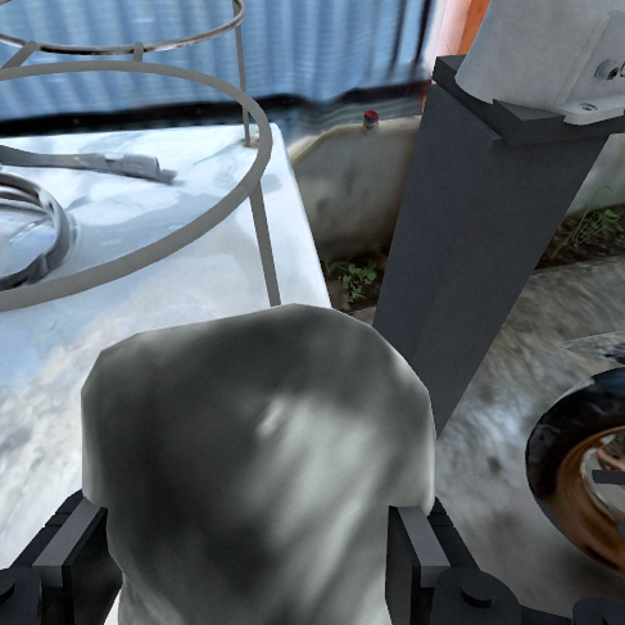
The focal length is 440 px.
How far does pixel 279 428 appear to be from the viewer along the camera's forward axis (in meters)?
0.089

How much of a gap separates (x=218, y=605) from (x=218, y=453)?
0.032 m

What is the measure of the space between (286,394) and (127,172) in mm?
337

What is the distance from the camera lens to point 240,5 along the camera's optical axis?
0.954ft

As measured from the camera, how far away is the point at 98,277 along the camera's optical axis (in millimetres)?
103

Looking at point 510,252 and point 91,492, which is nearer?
point 91,492

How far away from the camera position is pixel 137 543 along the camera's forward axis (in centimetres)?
9.1

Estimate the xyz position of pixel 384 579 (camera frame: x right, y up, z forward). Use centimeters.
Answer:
(1.5, -5.7, 10.0)

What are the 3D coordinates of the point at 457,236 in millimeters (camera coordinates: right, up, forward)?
(167, 90, 530)

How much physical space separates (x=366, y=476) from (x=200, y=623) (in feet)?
0.146

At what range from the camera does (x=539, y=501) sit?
955mm

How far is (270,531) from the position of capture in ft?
0.298

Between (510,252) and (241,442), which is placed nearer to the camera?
(241,442)

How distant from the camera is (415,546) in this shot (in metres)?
0.084

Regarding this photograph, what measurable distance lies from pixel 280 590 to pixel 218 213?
0.091 meters

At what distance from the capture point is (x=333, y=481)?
9.3cm

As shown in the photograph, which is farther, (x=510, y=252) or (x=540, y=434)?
(x=540, y=434)
